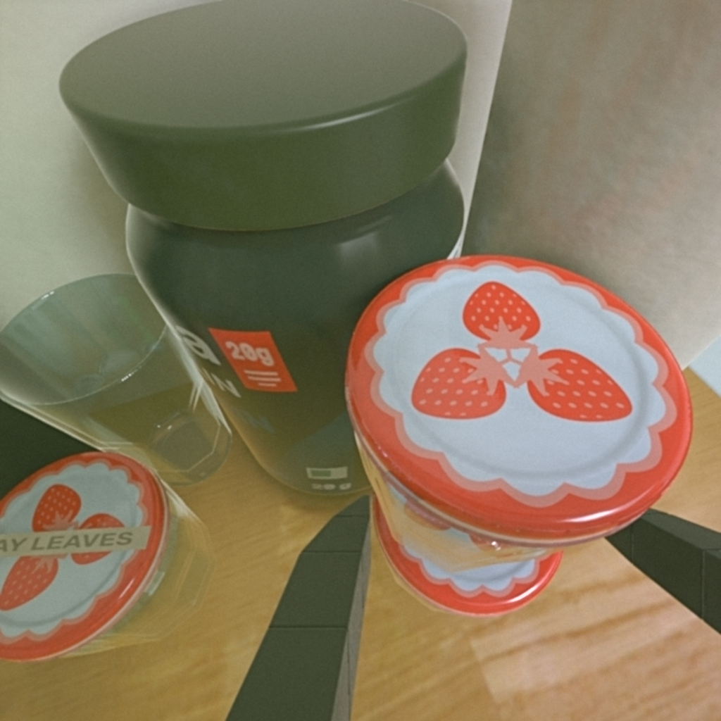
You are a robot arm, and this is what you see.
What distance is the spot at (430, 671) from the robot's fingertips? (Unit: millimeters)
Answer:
around 131mm
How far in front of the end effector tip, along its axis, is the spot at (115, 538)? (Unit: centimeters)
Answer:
around 2cm
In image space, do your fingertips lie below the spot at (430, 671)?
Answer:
no
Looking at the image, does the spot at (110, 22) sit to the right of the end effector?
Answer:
no
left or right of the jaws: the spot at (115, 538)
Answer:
left
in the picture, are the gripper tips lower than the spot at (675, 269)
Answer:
yes
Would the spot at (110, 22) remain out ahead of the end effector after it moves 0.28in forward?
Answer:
yes
